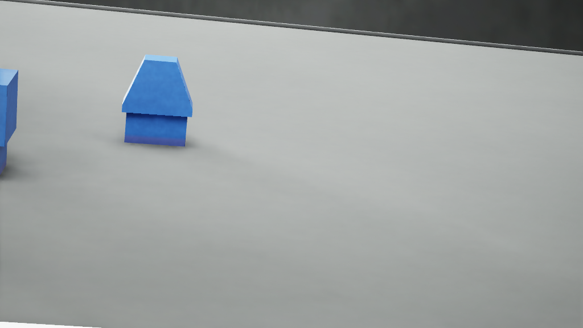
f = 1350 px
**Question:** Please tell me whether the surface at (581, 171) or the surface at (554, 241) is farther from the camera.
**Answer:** The surface at (581, 171).

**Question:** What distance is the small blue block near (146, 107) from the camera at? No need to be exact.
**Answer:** 0.41 m.

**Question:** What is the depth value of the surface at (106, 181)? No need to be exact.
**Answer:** 0.37 m.

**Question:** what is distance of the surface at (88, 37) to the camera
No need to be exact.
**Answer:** 0.58 m.

